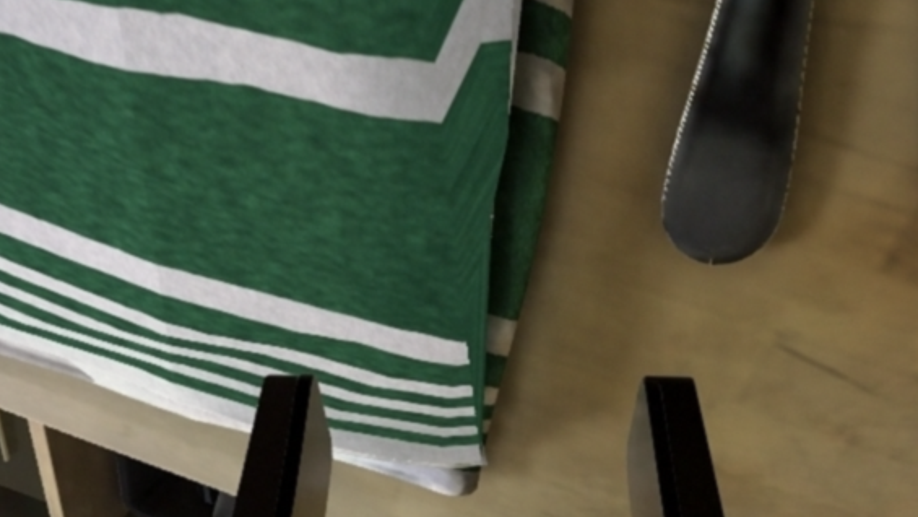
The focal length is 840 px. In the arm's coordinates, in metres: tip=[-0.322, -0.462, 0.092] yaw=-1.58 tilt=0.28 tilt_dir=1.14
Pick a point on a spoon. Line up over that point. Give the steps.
Spoon: at (746, 197)
Going straight down, the gripper lands at: (556, 174)
Gap right in the image ≈ 0.036 m
Gap up in the image ≈ 0.004 m
Image right, in the arm's axes = (cos(yaw), sin(yaw)) = (cos(-1.58), sin(-1.58)) = (-0.009, -1.000)
Image up, in the arm's axes = (-sin(yaw), cos(yaw)) = (1.000, -0.009)
Move = gap right * image right + gap up * image up = 0.036 * (-0.009, -1.000) + 0.004 * (1.000, -0.009) = (0.004, -0.036) m
Goal = tip + move = (-0.322, -0.462) + (0.004, -0.036) = (-0.318, -0.498) m
Distance to move = sqrt(0.004^2 + (-0.036)^2) = 0.036 m
Lined up before moving (within 0.02 m)? 0.036 >= 0.02, so no
